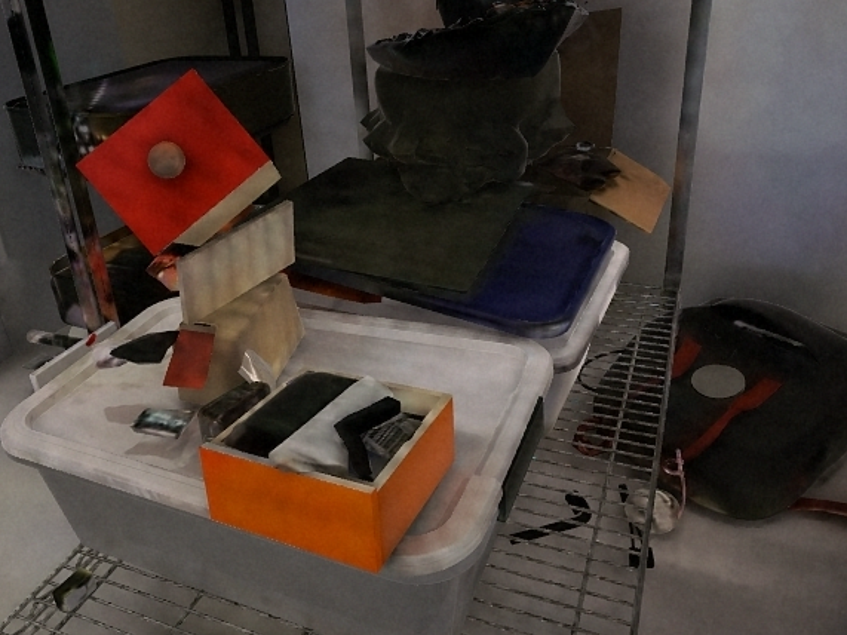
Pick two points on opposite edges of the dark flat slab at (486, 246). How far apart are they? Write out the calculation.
True span ≈ 38.9 cm
Opposite edges: (290, 190), (596, 278)
Span in the image = √((596 − 290)² + (278 − 190)²) = 318 px
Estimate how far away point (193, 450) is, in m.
0.609
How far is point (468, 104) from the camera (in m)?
0.807
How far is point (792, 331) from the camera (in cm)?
97.3
